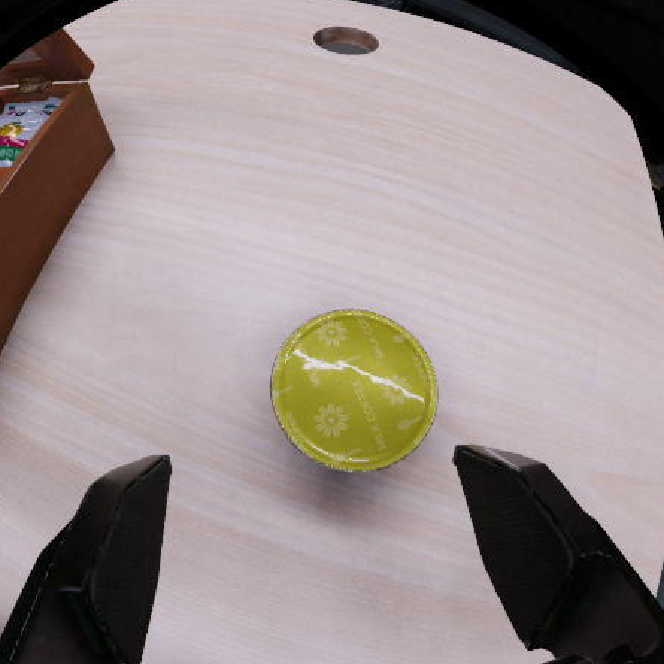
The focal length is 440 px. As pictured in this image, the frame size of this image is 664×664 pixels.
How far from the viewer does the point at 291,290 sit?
0.612 ft

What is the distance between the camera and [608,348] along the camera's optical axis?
0.628 ft

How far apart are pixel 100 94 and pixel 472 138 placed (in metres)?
0.245

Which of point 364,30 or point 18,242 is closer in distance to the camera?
point 18,242

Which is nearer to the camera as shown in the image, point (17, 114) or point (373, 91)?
point (17, 114)

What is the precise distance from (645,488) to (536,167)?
19.0 centimetres

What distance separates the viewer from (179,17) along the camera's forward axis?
0.953ft

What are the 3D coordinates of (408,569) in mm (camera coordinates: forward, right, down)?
(144, 30, 87)

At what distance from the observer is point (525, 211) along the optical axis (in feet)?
0.726

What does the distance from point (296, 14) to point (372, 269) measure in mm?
261

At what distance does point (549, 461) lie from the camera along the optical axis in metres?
0.166

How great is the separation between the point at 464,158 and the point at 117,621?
258 mm

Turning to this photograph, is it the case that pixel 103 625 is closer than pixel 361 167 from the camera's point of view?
Yes

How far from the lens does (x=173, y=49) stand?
26.5cm

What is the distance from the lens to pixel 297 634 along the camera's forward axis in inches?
5.13

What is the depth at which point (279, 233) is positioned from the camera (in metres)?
0.198

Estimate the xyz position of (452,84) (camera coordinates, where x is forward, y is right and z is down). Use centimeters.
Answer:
(26.7, 8.7, -17.4)
